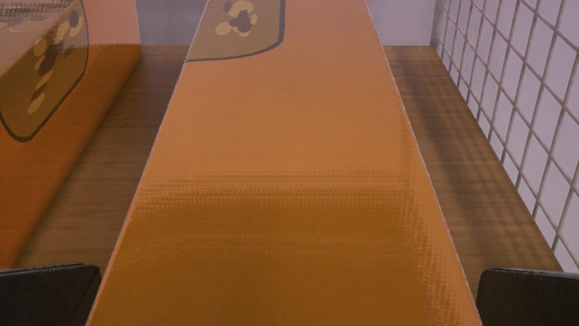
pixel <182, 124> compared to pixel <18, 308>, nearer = Pixel <18, 308>
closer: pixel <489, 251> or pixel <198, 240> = Pixel <198, 240>
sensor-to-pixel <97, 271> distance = 9.4 cm
